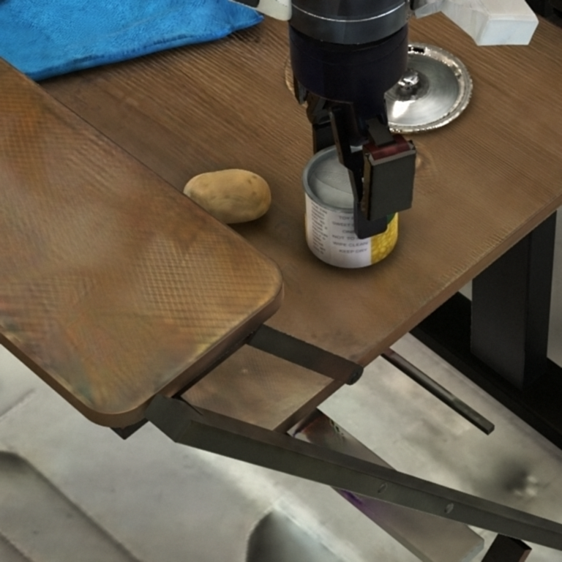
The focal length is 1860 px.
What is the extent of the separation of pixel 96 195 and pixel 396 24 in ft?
0.709

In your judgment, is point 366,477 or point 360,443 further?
point 360,443

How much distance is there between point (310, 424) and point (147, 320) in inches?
22.80

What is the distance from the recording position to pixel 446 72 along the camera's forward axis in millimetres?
1410

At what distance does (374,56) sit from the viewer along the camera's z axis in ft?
3.717

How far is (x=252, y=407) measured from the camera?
1213mm

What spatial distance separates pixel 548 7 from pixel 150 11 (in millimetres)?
373

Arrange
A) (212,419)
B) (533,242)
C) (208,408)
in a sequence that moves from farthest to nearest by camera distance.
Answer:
(533,242), (208,408), (212,419)

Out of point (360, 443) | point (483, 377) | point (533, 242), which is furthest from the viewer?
point (483, 377)

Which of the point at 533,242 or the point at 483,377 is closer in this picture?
the point at 533,242

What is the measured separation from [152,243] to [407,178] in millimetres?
167

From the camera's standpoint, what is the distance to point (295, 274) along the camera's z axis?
4.219 feet

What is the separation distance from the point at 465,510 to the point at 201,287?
1.341 feet

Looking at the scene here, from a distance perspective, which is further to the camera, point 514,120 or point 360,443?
point 360,443

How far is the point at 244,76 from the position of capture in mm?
1417

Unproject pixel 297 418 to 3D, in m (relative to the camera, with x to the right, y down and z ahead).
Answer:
(0.011, 0.090, 1.217)

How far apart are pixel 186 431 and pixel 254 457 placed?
0.089m

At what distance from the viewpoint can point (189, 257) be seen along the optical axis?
1129mm

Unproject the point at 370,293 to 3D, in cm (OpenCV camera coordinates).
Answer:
(6.1, 0.8, 127.2)

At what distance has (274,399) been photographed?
1.216m

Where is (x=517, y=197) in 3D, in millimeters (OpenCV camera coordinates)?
(168, -59, 1325)

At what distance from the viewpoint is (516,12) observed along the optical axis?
112.6 cm

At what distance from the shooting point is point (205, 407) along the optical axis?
121.4 cm
